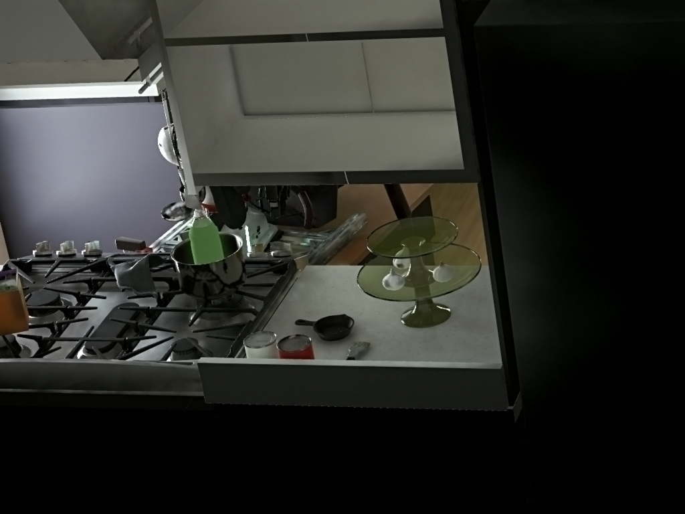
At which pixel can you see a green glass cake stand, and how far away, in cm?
(411, 245), 474.1 cm

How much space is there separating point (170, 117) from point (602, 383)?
2.59 metres

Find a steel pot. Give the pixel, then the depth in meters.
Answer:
[214, 277], 4.967 meters

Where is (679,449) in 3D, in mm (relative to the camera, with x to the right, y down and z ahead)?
(692, 395, 4389)

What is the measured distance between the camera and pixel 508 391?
4.43 m

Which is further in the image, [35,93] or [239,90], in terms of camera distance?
[35,93]

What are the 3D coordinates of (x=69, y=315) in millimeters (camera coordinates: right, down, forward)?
(-651, 140, 5100)

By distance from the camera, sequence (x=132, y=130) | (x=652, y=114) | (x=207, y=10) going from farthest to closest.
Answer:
(x=132, y=130) → (x=207, y=10) → (x=652, y=114)

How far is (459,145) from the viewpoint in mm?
4318

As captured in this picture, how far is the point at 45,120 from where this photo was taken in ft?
21.67

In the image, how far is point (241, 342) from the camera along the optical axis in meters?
4.83

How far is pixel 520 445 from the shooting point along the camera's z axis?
450.2 cm

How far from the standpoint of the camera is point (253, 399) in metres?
4.62

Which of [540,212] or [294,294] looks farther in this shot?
[294,294]

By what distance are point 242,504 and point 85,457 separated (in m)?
0.39

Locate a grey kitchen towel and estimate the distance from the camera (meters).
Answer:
[139,284], 5.107 meters

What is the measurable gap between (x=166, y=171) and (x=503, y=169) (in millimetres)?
2499

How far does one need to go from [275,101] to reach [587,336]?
863 mm

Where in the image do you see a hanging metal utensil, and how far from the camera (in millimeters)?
(172, 213), 4618 millimeters

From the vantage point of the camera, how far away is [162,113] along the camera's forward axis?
6.47 metres

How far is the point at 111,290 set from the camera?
17.446 feet
